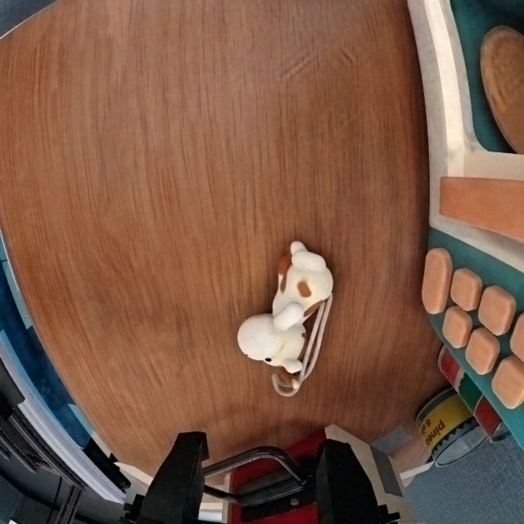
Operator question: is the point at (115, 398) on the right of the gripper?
no
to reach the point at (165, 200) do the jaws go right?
no
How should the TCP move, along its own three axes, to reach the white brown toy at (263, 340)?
0 centimetres to the right, 3 centimetres up, 4 centimetres forward
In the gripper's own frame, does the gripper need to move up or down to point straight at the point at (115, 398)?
down
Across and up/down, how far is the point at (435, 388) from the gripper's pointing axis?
15 centimetres to the right, 6 centimetres down
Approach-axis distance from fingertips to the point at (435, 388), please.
approx. 7 centimetres
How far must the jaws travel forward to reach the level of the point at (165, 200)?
approx. 7 centimetres
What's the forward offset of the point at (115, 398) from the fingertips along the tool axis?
approx. 7 centimetres
